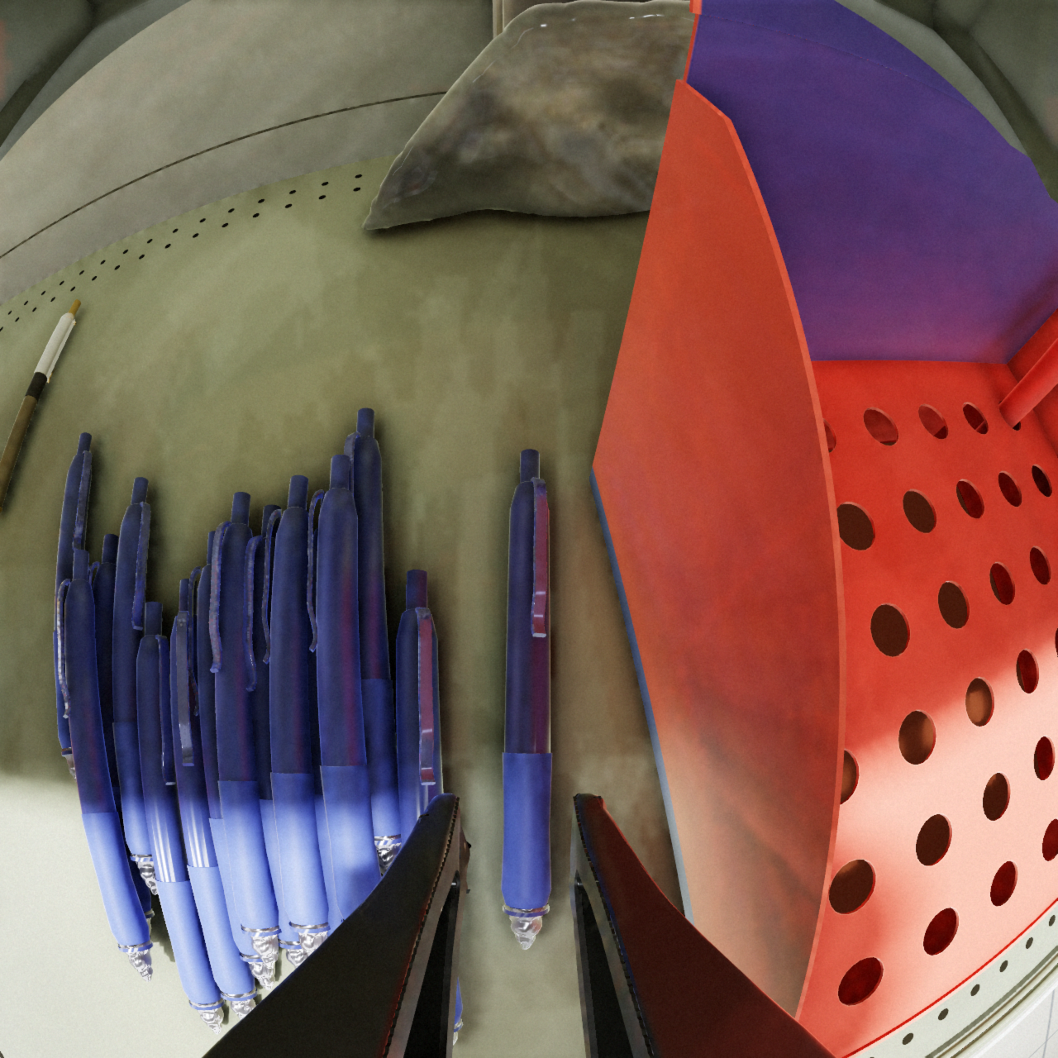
**Question:** The blue pen at <528, 706>: how wide? Give it in cm. Leave out the unit.
**Answer:** 1.2

